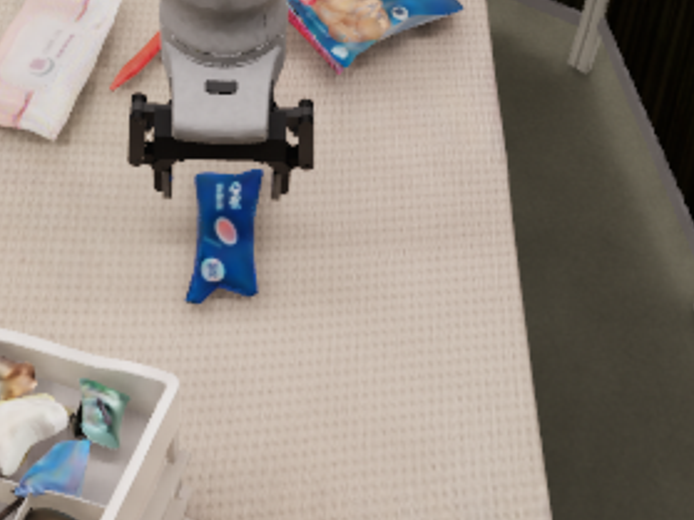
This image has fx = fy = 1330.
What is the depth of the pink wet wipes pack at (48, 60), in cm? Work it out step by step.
Real size ≈ 8.8 cm
Endpoints: (2, 37), (86, 79)
Size in pixels = √((86 - 2)² + (79 - 37)²) = 94 px
Depth = focal length · real size / size in pixels = 1330 · 8.8 / 94 = 124.5 cm
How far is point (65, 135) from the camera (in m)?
1.199
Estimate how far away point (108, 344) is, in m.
1.084
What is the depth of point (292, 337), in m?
1.112
